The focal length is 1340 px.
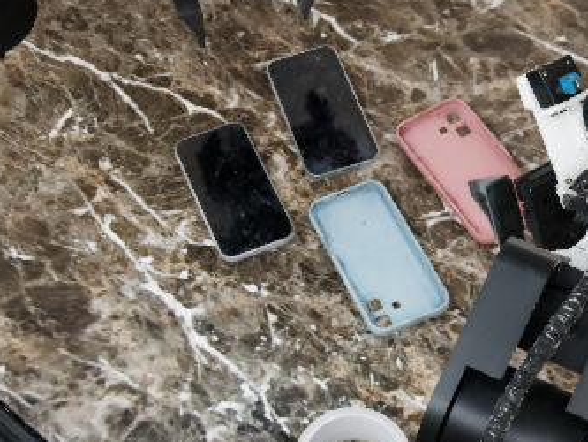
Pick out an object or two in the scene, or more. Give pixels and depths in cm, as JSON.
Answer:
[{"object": "light blue phone case", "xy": [362, 250], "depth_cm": 119.8}, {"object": "black phone", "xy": [218, 165], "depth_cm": 125.4}]

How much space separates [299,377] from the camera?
44.71 inches

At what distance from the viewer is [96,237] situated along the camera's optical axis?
4.032 ft

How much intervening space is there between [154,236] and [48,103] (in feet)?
0.66

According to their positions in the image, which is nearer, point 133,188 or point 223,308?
point 223,308

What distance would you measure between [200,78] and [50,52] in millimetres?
164

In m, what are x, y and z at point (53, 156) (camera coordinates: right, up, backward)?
(-0.232, 0.062, -1.285)

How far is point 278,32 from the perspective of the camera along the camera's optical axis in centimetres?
135.3

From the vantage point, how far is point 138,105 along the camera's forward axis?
1.31 metres

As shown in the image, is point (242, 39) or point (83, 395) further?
point (242, 39)

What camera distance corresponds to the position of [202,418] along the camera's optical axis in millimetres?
1121

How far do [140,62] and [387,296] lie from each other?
1.209 feet

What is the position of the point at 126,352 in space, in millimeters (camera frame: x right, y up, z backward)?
(-145, -114, -1160)

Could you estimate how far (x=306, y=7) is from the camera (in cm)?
123.6

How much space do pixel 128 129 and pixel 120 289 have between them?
180 millimetres

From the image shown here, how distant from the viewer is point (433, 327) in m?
1.15

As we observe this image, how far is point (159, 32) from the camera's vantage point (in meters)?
1.36

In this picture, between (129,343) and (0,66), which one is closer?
(129,343)
